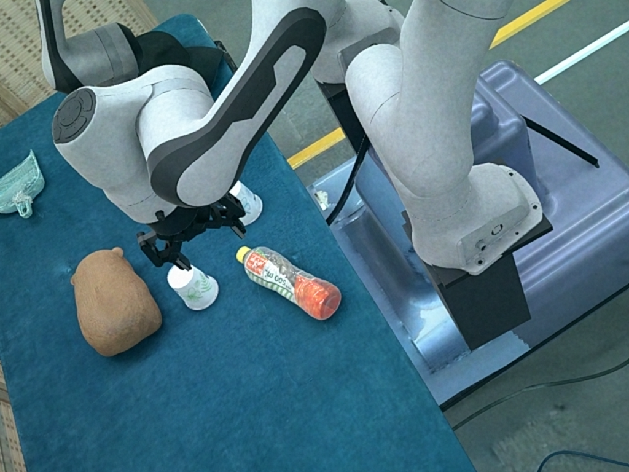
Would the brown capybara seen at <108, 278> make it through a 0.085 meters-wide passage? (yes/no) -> No.
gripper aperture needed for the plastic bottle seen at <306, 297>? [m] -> About 0.06 meters.
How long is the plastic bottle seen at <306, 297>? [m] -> I make the plastic bottle seen at <306, 297> about 0.20 meters.
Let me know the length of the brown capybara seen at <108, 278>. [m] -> My estimate is 0.20 meters.
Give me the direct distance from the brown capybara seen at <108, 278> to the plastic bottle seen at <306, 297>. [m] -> About 0.38 meters.
